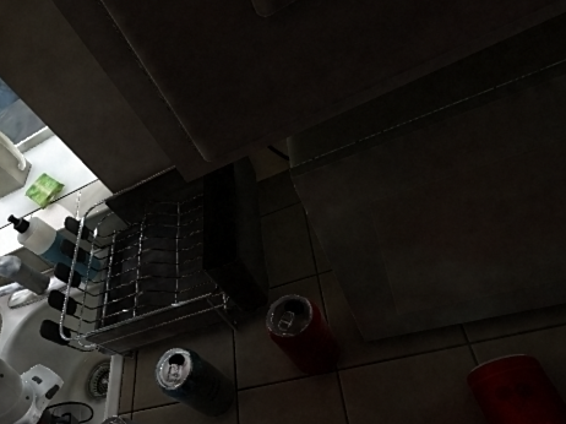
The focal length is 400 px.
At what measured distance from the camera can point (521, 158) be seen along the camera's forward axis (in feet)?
1.05

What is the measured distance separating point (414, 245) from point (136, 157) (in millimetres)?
533

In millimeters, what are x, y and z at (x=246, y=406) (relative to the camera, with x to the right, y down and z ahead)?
(-52, 278, 512)

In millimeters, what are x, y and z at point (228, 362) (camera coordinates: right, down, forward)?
(-86, 236, 568)

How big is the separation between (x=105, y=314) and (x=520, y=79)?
656mm

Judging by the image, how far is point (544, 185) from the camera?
342mm

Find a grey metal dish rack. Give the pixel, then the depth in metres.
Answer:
(150,205), 0.779 metres

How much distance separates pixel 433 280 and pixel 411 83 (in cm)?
19.1

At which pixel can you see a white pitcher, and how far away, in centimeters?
[4, 159], 97.5 centimeters

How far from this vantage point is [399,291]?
16.88 inches

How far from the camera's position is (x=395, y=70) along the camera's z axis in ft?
0.72

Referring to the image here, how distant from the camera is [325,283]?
0.61m

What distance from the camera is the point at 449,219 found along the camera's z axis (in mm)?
358

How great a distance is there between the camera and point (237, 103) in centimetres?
21.4

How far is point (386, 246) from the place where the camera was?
37.4 cm
